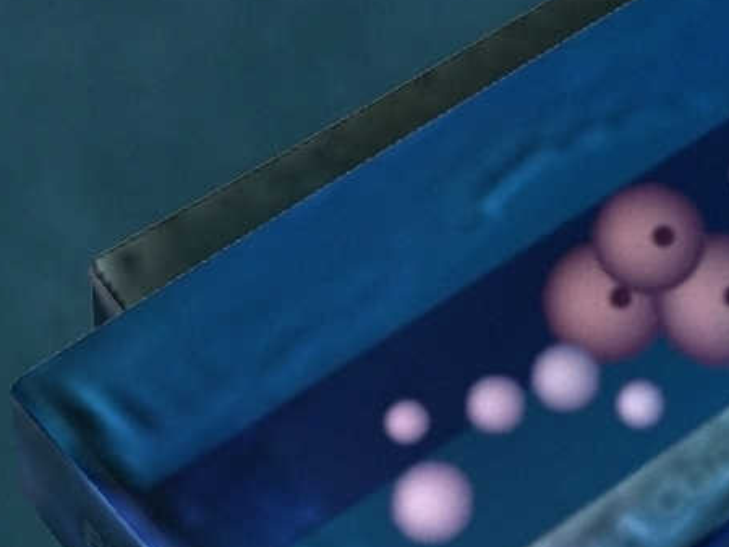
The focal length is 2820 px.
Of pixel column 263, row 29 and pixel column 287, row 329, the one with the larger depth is pixel column 263, row 29.
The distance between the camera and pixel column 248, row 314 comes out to 275 mm.
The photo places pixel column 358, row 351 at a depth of 273 mm.
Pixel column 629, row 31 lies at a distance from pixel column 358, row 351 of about 49 mm.
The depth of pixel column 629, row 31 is 296 mm.
